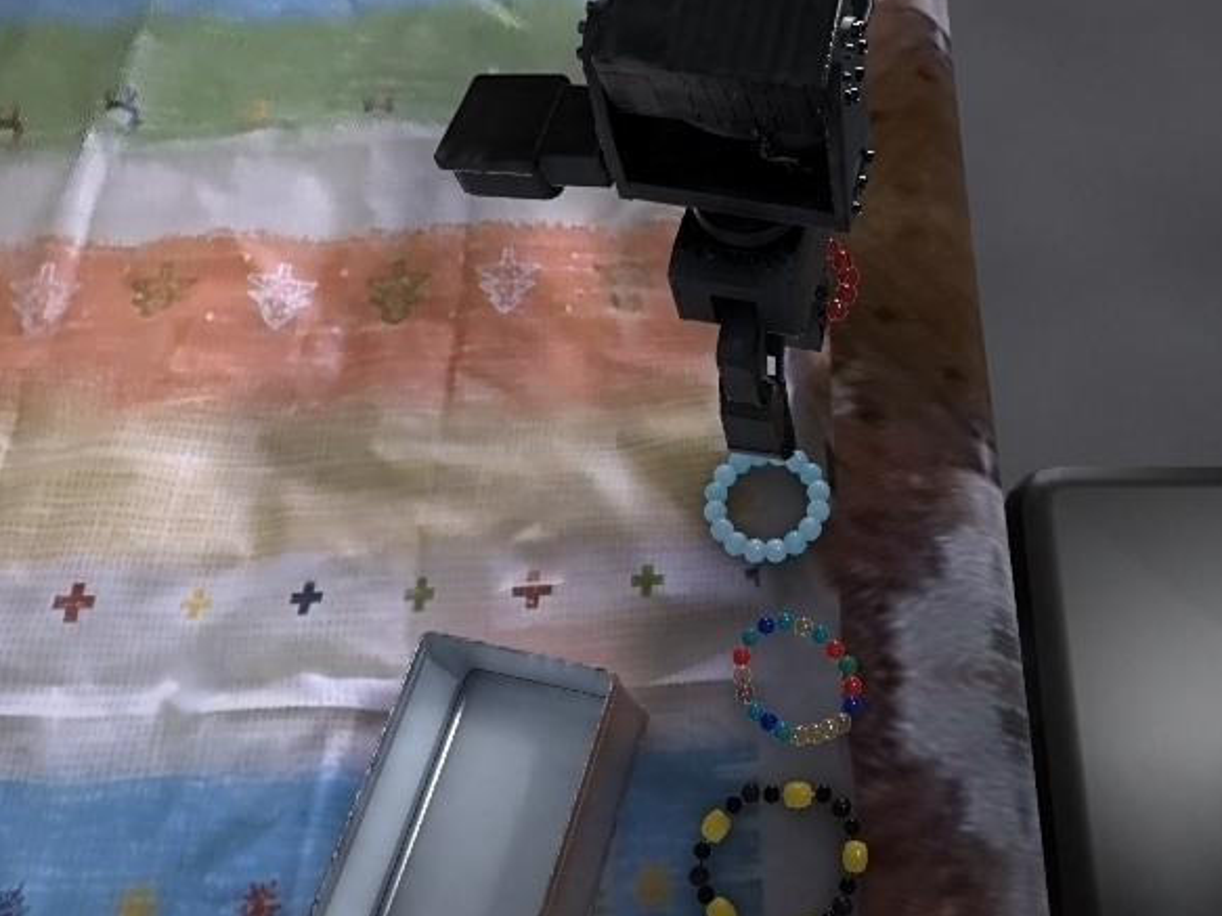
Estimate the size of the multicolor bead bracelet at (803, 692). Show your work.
Real span ≈ 6.8 cm
Opposite edges: (756, 626), (834, 735)
Span in pixels = √((834 - 756)² + (735 - 626)²) = 134 px
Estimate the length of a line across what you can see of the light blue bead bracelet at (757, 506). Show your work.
Real span ≈ 6.6 cm
Opposite edges: (706, 506), (827, 506)
Span in pixels = 827 - 706 = 121 px
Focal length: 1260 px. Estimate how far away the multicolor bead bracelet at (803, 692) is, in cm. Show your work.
Distance from the camera = focal length × real span / span in pixels = 1260 × 6.8 / 134 = 63.9 cm
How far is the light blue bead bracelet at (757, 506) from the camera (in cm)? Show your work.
Distance from the camera = focal length × real span / span in pixels = 1260 × 6.6 / 121 = 68.7 cm
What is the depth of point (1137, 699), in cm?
92.2
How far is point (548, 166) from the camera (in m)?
0.51
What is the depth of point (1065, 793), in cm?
89.4
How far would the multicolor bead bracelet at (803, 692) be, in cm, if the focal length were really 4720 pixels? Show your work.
Distance from the camera = focal length × real span / span in pixels = 4720 × 6.8 / 134 = 239.5 cm
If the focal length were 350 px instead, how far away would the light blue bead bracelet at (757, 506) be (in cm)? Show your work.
Distance from the camera = focal length × real span / span in pixels = 350 × 6.6 / 121 = 19.1 cm
